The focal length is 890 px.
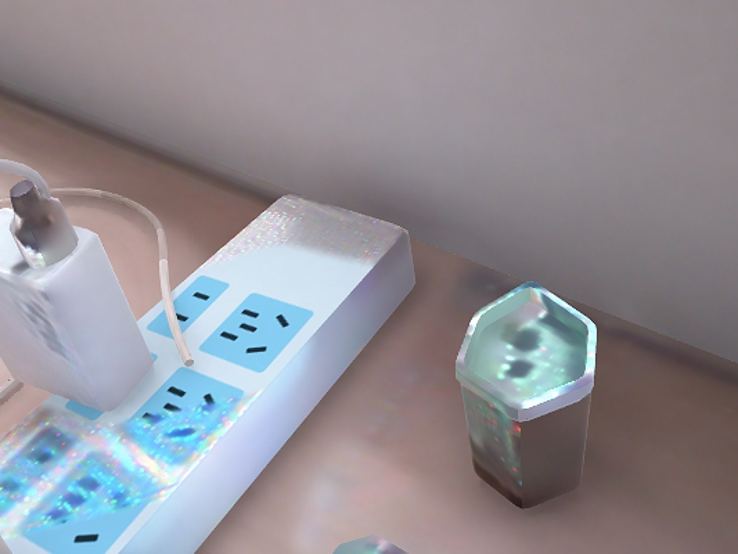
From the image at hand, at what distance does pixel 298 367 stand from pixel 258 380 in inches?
0.61

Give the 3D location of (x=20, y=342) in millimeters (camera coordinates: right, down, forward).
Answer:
(-115, 22, 292)

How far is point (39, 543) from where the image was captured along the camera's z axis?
25.7 centimetres

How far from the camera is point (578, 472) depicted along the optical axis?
26.6 cm

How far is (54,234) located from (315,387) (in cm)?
10.5

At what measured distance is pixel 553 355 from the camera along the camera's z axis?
0.845 feet

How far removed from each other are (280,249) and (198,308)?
4.1cm

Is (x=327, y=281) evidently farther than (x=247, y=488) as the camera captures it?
Yes

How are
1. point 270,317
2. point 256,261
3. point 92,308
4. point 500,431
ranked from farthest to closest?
point 256,261 → point 270,317 → point 92,308 → point 500,431

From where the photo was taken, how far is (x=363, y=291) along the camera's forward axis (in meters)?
0.328

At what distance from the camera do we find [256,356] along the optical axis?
30.4cm

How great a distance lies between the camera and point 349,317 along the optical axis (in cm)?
32.4

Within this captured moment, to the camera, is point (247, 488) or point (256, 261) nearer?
point (247, 488)

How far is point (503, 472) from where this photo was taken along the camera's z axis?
26.4 centimetres

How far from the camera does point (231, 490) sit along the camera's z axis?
0.287m

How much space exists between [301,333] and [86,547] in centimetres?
9.9

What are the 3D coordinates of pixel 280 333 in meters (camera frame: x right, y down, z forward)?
(-0.031, 0.020, 0.312)
